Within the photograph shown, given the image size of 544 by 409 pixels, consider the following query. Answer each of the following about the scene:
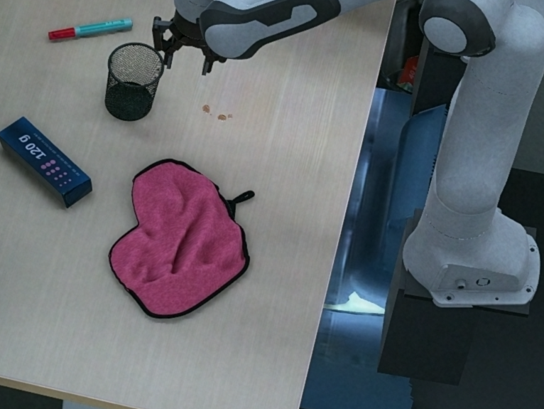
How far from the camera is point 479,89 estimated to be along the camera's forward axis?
409.7cm

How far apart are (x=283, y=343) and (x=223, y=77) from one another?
1.735 feet

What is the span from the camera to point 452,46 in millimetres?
3965

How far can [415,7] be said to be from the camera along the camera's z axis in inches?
208.48

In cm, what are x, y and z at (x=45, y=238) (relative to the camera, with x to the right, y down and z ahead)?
(-36.3, 5.5, 448.6)

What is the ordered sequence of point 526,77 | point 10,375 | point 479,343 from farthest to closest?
point 479,343 → point 10,375 → point 526,77

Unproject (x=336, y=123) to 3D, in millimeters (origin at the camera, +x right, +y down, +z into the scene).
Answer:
(108, -136, 4677)

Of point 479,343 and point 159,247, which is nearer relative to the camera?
point 159,247

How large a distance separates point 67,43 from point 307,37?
1.349ft

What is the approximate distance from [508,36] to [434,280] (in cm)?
59.1

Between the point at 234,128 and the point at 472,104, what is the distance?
63.3 cm

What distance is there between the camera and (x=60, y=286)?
443.8cm

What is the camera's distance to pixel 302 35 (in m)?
4.78

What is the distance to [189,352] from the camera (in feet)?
14.41

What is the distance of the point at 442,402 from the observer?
4.96 meters

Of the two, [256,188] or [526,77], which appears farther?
[256,188]

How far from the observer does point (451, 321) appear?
456.3 centimetres

